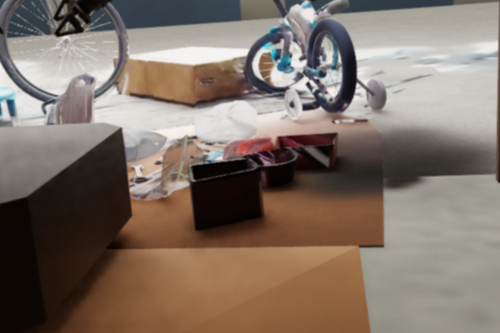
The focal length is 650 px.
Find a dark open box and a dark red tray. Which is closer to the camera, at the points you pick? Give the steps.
Dark open box: pixel (219, 204), depth ≈ 149.6 cm
Dark red tray: pixel (318, 157), depth ≈ 188.0 cm
Depths: 149.6 < 188.0
Closer to the camera: dark open box
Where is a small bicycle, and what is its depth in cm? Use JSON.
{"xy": [305, 26], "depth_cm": 277.9}
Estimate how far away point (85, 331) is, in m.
1.080
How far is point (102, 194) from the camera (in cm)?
130.2
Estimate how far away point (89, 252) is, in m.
1.224
